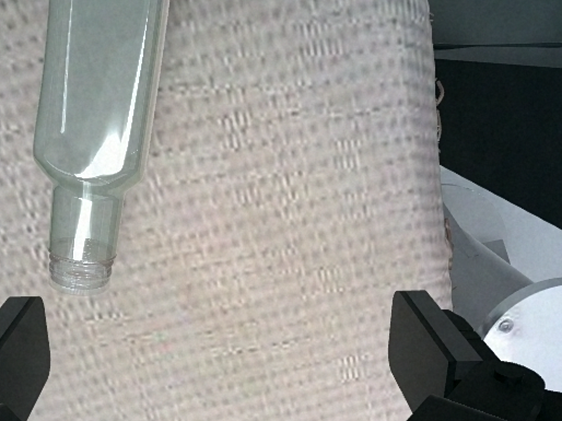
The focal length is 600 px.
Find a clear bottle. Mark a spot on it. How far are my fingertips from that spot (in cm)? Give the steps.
Where the fingertips would meet: pixel (220, 317), depth ≈ 15.5 cm
Clear bottle: pixel (113, 93), depth ≈ 29.8 cm
Ahead = object depth − fingertip depth = 29.8 − 15.5 = 14.3 cm
Right of the fingertips ≈ -5.8 cm
Down from the fingertips ≈ -9.8 cm
Total distance = √(ahead² + right² + down²) = √(14.3² + (-5.8)² + (-9.8)²) = 18.3 cm
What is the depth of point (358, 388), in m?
0.436
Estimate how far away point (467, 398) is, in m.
0.099
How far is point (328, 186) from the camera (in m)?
0.383
